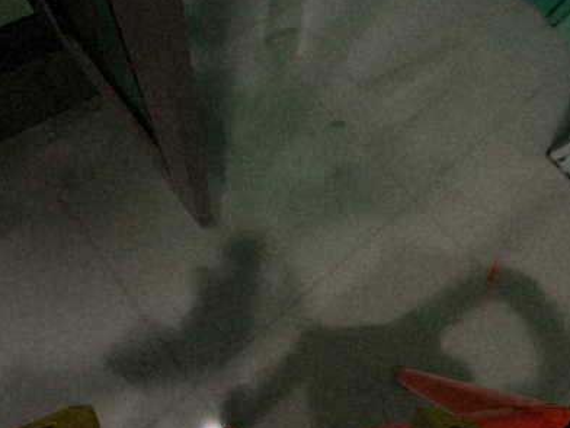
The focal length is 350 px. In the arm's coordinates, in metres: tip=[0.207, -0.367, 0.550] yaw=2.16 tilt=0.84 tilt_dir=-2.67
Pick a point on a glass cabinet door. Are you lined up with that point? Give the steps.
Glass cabinet door: pixel (144, 44)
Going straight down, the gripper lands at: (233, 356)
Error right in the picture ≈ -0.072 m
Error up in the picture ≈ 0.208 m
Picture right, in the arm's axes = (cos(yaw), sin(yaw)) = (cos(2.16), sin(2.16)) = (-0.556, 0.831)
Picture up, in the arm's axes = (-sin(yaw), cos(yaw)) = (-0.831, -0.556)
Move = error right * picture right + error up * picture up = -0.072 * (-0.556, 0.831) + 0.208 * (-0.831, -0.556) = (-0.133, -0.175) m
Goal = tip + move = (0.207, -0.367) + (-0.133, -0.175) = (0.074, -0.542) m
Length of the move = sqrt((-0.133)^2 + (-0.175)^2) = 0.220 m
Lined up (within 0.02 m)? 0.220 >= 0.02, so no
